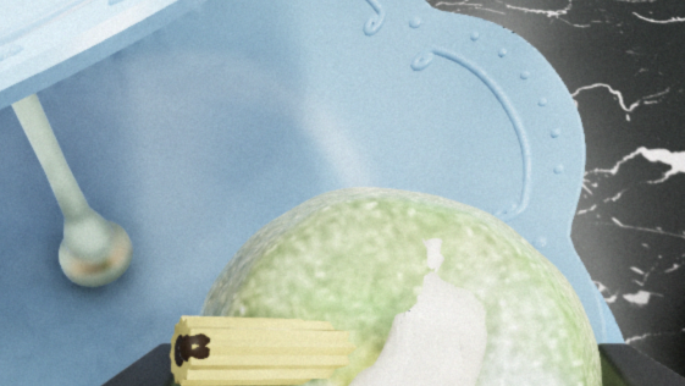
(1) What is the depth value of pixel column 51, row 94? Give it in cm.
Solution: approx. 20.7 cm
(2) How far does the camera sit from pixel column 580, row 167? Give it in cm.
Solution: approx. 15.6 cm
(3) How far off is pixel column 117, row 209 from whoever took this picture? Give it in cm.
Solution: approx. 18.3 cm
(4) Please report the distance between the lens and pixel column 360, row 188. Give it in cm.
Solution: approx. 10.2 cm
